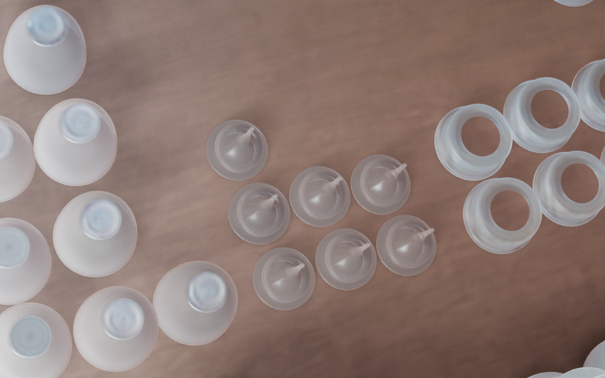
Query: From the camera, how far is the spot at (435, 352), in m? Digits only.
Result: 0.764
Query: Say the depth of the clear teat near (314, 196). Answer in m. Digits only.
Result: 0.749
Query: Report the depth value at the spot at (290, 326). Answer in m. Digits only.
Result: 0.750
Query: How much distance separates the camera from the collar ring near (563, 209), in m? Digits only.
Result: 0.780
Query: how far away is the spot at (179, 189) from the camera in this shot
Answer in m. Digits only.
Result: 0.753
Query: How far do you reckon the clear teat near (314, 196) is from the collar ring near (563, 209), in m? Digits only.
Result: 0.146
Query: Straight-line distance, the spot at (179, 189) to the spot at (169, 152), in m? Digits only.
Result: 0.021
